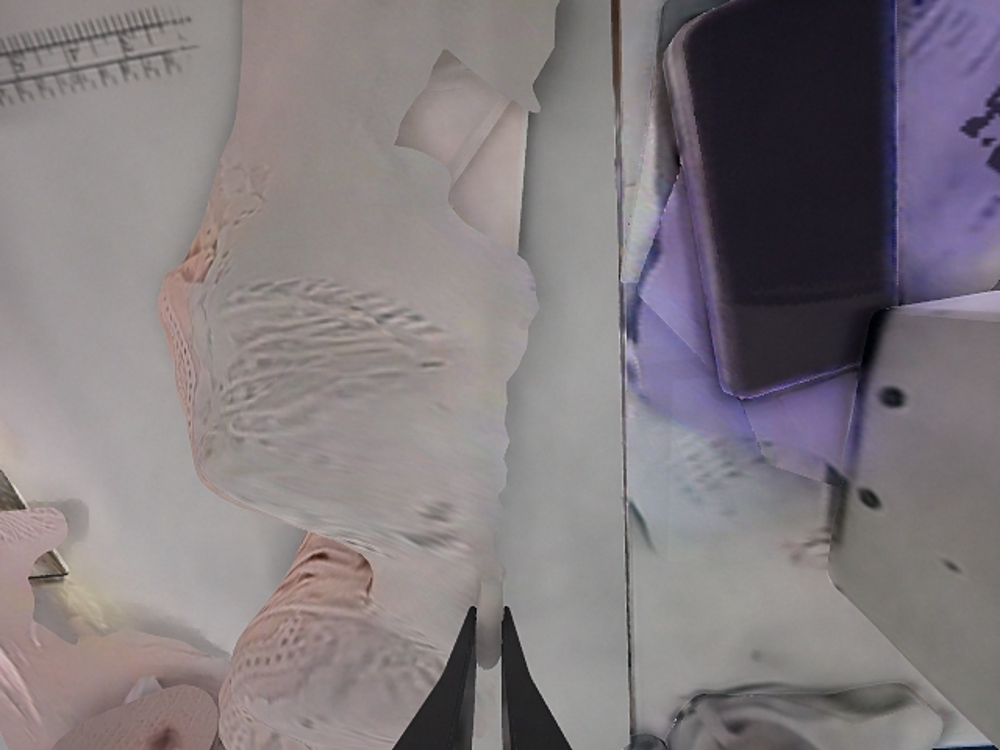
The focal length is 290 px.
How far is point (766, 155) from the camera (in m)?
0.123
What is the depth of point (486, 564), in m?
0.106
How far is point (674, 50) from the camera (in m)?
0.115
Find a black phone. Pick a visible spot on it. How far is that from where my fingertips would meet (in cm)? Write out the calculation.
Where the fingertips would meet: pixel (491, 622), depth ≈ 10.7 cm
Black phone: pixel (782, 164), depth ≈ 12.3 cm
Ahead = object depth − fingertip depth = 12.3 − 10.7 = 1.6 cm
Right of the fingertips ≈ 12.1 cm
Down from the fingertips ≈ -17.8 cm
Total distance = √(ahead² + right² + down²) = √(1.6² + 12.1² + (-17.8)²) = 21.6 cm
